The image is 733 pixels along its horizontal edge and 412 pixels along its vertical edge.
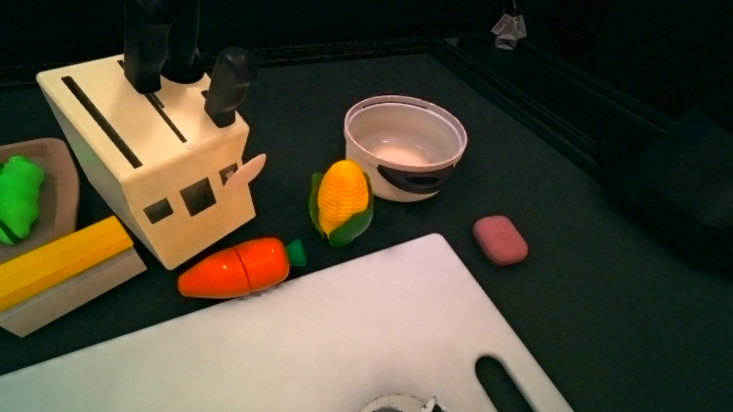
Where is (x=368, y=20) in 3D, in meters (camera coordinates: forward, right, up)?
(0.500, 0.004, 0.296)

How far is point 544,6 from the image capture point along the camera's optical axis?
1.840 ft

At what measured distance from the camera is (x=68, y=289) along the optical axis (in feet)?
0.629

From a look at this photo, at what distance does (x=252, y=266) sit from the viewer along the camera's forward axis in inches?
7.93

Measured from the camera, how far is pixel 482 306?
0.737ft

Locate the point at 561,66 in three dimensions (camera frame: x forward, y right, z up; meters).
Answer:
(0.540, 0.336, 0.241)

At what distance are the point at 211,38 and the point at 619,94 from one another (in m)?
0.601

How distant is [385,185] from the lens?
0.277 metres

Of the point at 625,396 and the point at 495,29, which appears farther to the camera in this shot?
the point at 495,29

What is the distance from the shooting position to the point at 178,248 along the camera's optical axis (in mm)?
218

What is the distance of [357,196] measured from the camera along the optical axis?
8.42 inches

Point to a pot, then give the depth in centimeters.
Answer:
(418, 137), 35.4 centimeters

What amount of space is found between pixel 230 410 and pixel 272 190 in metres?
0.178

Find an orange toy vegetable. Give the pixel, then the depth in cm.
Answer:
(258,273), 20.3 cm

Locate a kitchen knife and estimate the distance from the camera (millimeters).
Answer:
(152, 35), 132 millimeters

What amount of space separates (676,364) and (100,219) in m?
0.443

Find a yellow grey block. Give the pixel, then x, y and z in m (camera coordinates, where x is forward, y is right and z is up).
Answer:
(124, 266), at (0.211, -0.163, -0.041)

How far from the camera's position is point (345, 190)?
20.8cm

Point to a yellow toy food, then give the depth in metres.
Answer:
(342, 216), 0.220 metres

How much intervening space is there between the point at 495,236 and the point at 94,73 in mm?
275

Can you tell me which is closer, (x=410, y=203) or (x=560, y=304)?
(x=560, y=304)

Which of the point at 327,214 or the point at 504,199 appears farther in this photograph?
the point at 504,199
